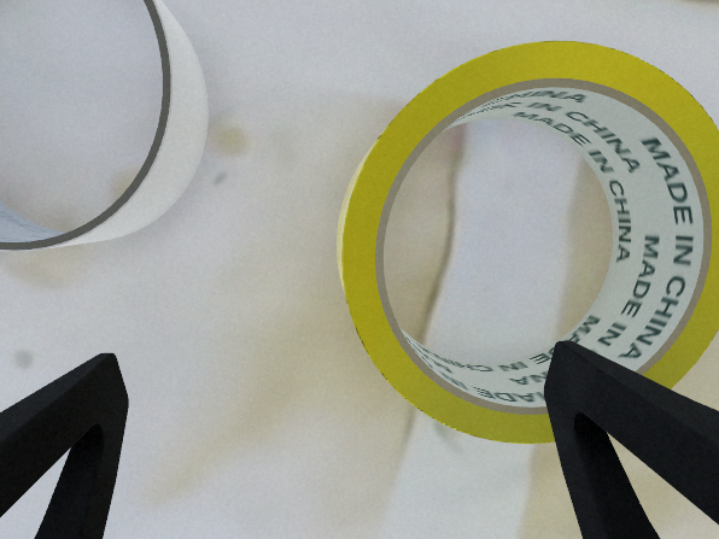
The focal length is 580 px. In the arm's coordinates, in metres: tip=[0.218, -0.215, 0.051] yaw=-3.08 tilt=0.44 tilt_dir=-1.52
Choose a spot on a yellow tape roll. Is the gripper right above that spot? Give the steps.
Yellow tape roll: pixel (674, 238)
Spot straight below the gripper: (329, 313)
Error right in the image: about 0.089 m
Error up in the image: about 0.023 m
Image right, in the arm's axes = (cos(yaw), sin(yaw)) = (cos(-3.08), sin(-3.08)) = (-0.998, -0.062)
Image up, in the arm's axes = (-sin(yaw), cos(yaw)) = (0.062, -0.998)
Move = error right * image right + error up * image up = 0.089 * (-0.998, -0.062) + 0.023 * (0.062, -0.998) = (-0.087, -0.028) m
New position = tip + move = (0.218, -0.215) + (-0.087, -0.028) = (0.131, -0.243) m
Distance to move = sqrt((-0.087)^2 + (-0.028)^2) = 0.091 m
Lined up (within 0.02 m)? 0.091 >= 0.02, so no
